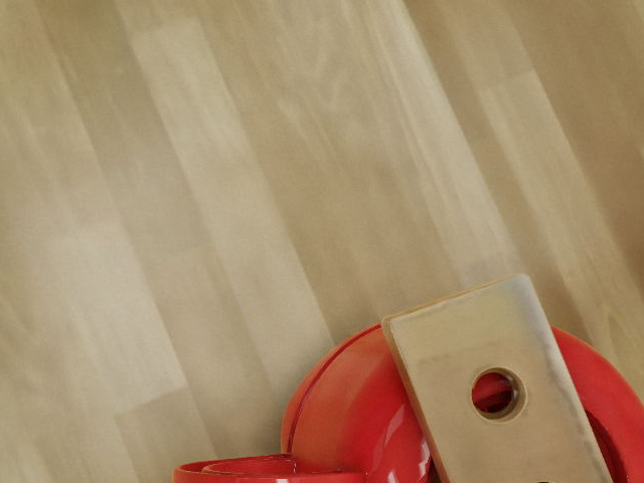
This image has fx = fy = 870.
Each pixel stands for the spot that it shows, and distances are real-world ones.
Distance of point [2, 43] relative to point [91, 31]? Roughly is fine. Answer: ~3 centimeters
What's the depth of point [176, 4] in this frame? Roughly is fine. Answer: ~32 centimeters
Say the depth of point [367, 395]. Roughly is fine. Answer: ~24 centimeters
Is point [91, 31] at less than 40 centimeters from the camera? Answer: Yes
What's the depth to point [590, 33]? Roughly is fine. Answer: ~35 centimeters
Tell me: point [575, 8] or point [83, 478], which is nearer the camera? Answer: Point [83, 478]
